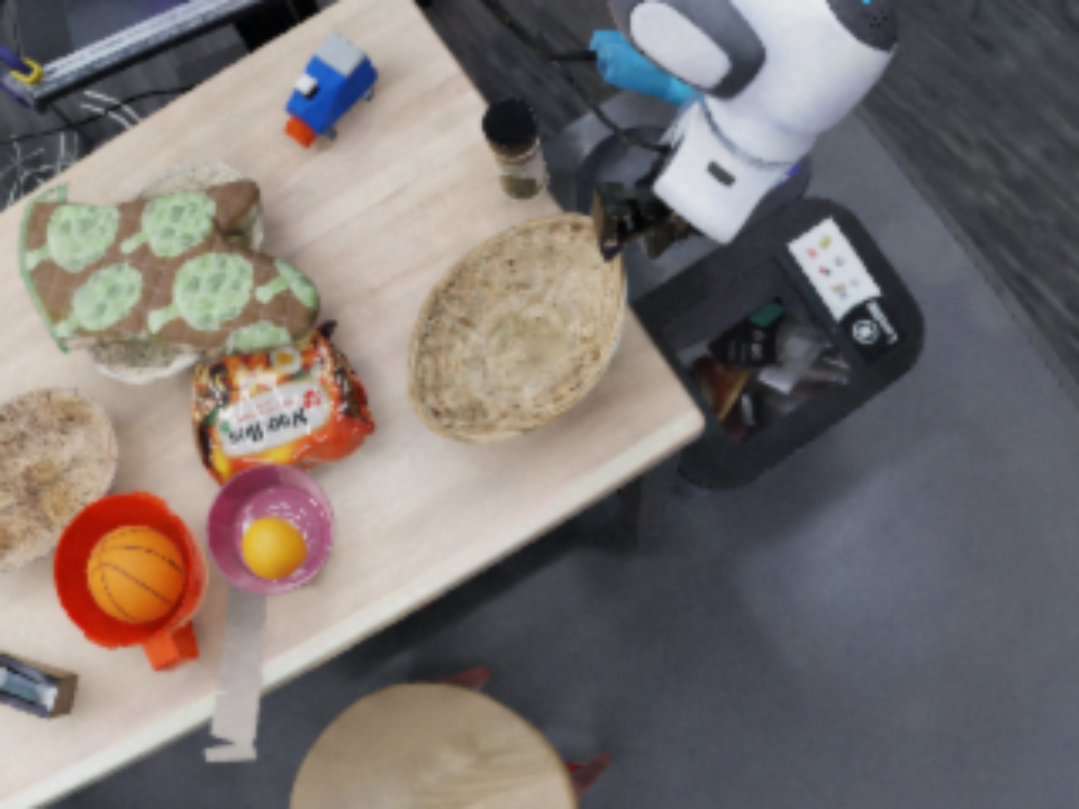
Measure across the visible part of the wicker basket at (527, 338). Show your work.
Actual span ≈ 17.1 cm
Opposite edges: (456, 260), (574, 404)
Span in pixels = √((574 - 456)² + (404 - 260)²) = 186 px
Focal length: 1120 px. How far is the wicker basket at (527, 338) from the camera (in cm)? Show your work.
Depth = focal length × actual span / span in pixels = 1120 × 17.1 / 186 = 103.0 cm
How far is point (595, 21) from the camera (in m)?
2.261
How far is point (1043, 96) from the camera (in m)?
2.010
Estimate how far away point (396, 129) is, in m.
1.128
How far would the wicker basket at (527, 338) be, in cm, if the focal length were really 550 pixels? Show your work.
Depth = focal length × actual span / span in pixels = 550 × 17.1 / 186 = 50.6 cm
